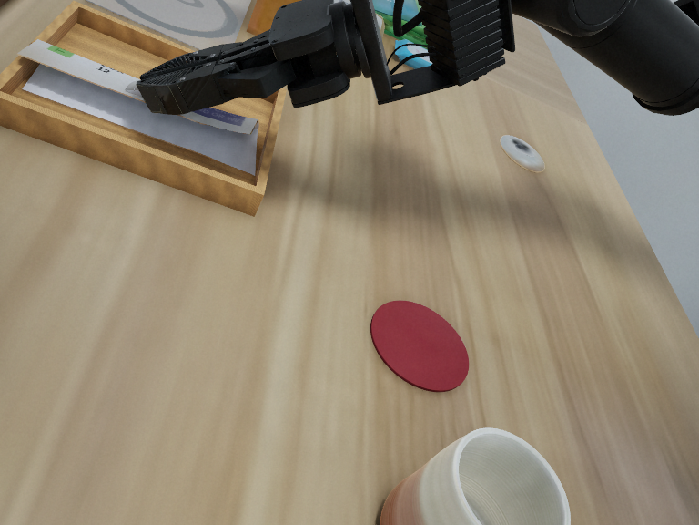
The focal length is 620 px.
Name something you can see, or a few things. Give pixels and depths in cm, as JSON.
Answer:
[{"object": "red round coaster", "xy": [416, 355], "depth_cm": 49.5}, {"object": "white sticker sheet", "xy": [97, 93], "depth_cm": 54.3}, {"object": "wooden tray wall", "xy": [69, 17], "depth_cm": 58.1}]

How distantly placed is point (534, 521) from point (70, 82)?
1.625 feet

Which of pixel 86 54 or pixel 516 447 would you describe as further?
pixel 86 54

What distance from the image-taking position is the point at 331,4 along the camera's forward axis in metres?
0.47

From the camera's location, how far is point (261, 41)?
1.598ft

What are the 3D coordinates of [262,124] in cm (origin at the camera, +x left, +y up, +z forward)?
(8.7, 13.8, 62.5)

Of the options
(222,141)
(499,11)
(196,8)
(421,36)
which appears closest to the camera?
(499,11)

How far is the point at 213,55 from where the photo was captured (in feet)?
1.63

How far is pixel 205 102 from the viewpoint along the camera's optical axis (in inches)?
19.20

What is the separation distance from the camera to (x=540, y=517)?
364 mm

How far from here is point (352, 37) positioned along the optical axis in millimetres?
456

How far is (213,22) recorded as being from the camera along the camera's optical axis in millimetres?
746

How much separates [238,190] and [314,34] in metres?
0.14

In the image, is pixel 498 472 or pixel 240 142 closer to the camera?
pixel 498 472

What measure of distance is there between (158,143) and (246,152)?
0.08m

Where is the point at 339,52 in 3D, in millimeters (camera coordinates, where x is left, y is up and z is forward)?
(8, 154, 458)

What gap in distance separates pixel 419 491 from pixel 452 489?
30 millimetres

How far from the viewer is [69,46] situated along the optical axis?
0.58m
